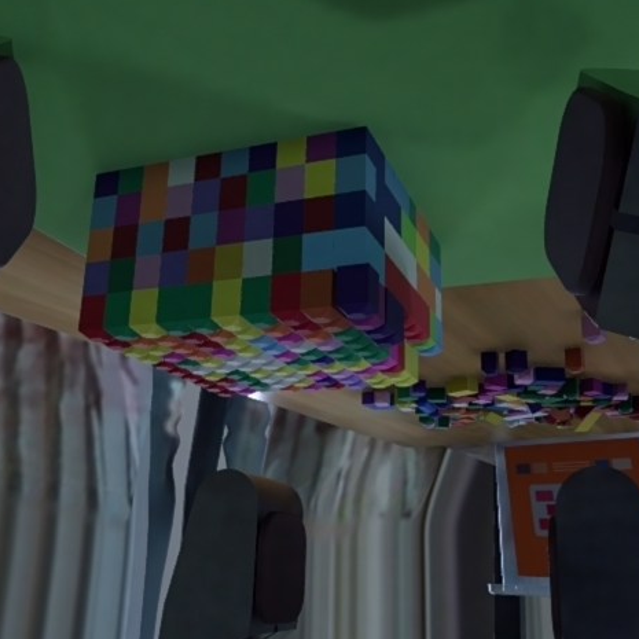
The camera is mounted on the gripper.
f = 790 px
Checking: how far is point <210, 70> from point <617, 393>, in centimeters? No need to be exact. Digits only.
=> 36
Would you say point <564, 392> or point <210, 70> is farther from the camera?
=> point <564, 392>
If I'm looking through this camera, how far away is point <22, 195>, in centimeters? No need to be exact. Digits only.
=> 13
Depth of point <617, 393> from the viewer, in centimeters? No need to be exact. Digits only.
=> 46
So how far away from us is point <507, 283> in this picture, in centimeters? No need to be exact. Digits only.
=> 31
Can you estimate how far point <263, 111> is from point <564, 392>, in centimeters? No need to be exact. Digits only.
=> 32
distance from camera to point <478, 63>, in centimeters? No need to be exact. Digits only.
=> 17
